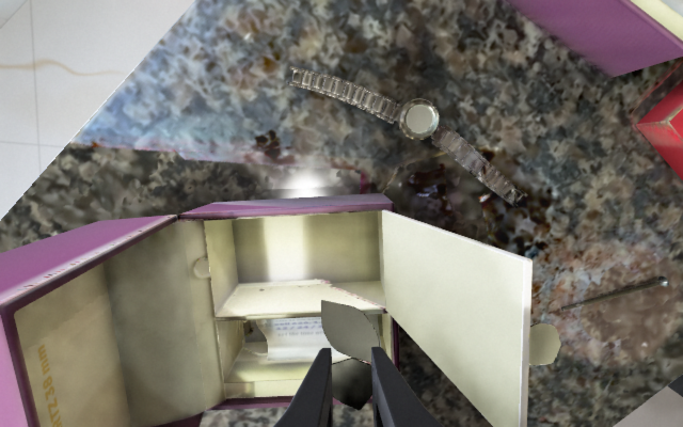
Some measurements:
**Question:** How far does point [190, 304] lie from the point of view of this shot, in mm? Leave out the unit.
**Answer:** 174

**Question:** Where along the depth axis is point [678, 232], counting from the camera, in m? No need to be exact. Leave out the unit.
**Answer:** 0.22

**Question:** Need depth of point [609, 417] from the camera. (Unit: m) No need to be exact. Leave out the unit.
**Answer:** 0.24

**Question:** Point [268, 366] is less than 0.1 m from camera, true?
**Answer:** No.

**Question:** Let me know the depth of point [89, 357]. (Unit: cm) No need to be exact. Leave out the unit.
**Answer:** 14

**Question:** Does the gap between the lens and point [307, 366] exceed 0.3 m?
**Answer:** No.

